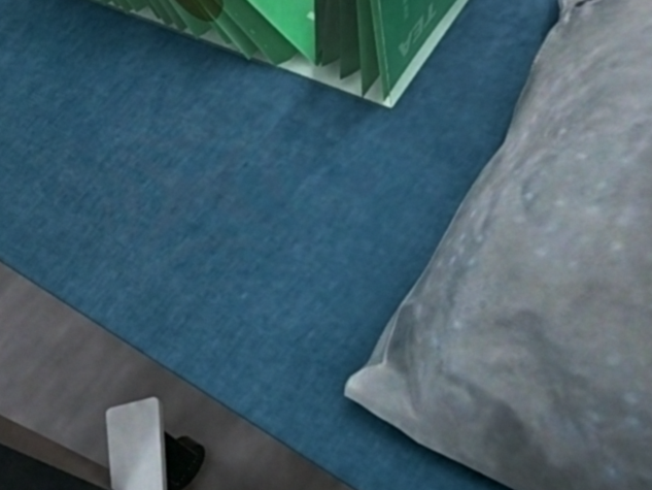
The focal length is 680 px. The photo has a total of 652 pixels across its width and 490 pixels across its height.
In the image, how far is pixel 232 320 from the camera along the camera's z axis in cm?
29.5

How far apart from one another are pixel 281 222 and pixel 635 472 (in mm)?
181

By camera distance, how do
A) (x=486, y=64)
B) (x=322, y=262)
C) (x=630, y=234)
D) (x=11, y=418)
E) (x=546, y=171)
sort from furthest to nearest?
1. (x=11, y=418)
2. (x=486, y=64)
3. (x=322, y=262)
4. (x=546, y=171)
5. (x=630, y=234)

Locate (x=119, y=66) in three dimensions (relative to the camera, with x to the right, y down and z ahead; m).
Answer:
(-0.115, -0.098, 0.389)

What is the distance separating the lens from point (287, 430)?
0.265 metres

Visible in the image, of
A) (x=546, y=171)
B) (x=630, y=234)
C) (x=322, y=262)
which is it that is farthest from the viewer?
(x=322, y=262)

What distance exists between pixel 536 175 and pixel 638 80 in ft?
0.185

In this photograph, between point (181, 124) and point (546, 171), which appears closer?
point (546, 171)

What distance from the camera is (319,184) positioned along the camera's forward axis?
0.325m

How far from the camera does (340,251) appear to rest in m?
0.304

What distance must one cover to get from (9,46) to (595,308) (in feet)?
1.194

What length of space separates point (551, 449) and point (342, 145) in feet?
0.578

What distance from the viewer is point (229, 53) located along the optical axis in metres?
0.380

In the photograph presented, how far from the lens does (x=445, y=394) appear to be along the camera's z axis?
23.1cm

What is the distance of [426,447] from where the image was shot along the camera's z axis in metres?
0.253

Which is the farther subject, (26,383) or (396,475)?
(26,383)

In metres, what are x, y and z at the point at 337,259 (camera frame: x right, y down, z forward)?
(0.005, 0.007, 0.302)

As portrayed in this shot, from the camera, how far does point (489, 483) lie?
243mm

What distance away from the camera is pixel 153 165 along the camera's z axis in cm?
34.8

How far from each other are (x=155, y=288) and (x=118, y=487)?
1.908 feet

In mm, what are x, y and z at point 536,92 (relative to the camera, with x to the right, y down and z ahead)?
(90, -65, 297)

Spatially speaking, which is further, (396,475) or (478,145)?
(478,145)

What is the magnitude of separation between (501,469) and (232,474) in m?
0.819
